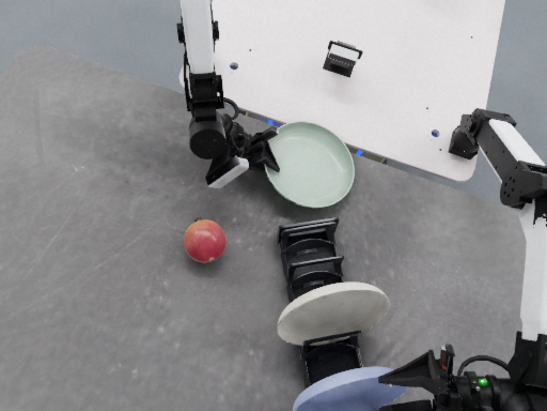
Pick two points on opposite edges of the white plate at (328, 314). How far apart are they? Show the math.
Physical span ≈ 19.3 cm
Edges: (277, 323), (388, 299)
Span in the image = sqrt((388 - 277)^2 + (323 - 299)^2) = 114 px
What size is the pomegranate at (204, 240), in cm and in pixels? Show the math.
Physical span ≈ 7.8 cm
Edges: (199, 262), (210, 220)
Span in the image = sqrt((210 - 199)^2 + (262 - 220)^2) = 43 px
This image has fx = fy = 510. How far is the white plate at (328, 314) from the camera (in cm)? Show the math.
Depth = focal length * physical span / span in the image = 510 * 19.3 / 114 = 86.3 cm
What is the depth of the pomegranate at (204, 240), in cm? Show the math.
Depth = focal length * physical span / span in the image = 510 * 7.8 / 43 = 92.5 cm
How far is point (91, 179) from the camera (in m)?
1.01
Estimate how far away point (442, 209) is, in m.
1.06
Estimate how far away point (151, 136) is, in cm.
105.5
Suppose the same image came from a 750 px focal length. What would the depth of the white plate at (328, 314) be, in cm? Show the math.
Depth = focal length * physical span / span in the image = 750 * 19.3 / 114 = 127.0 cm
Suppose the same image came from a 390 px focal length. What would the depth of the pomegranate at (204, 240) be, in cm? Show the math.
Depth = focal length * physical span / span in the image = 390 * 7.8 / 43 = 70.7 cm
